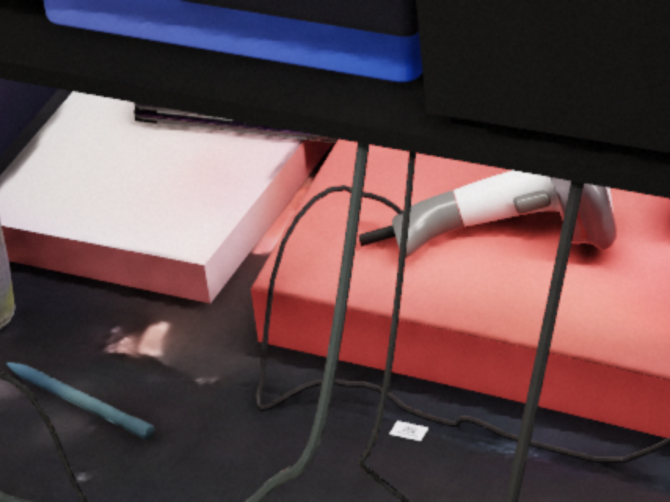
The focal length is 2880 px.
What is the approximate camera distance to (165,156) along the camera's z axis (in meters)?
2.17

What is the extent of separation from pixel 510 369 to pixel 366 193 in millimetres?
178

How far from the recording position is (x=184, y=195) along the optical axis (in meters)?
2.12

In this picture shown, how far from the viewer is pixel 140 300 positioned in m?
2.09

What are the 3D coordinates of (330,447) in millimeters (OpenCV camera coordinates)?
(-3, 133, 1939)

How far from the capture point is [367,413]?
6.443ft

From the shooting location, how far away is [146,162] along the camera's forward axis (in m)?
2.16

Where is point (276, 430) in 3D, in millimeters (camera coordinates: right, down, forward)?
(-39, 122, 1959)

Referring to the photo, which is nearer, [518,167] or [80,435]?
[518,167]

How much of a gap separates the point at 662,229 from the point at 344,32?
20.22 inches

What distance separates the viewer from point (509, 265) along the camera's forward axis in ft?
6.53

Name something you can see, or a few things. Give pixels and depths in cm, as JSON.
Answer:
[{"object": "hanging wire", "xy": [526, 443], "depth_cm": 149.7}, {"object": "blue pen", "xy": [43, 378], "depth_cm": 201.1}, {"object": "white label", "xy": [400, 427], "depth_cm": 194.6}]

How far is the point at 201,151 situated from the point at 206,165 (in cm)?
1.9

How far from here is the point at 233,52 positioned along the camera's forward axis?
1.59 metres

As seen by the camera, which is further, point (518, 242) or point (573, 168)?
point (518, 242)

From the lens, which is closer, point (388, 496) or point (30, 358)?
point (388, 496)

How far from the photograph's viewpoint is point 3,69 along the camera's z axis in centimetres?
161.9

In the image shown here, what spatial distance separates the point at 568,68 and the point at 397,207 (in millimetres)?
571
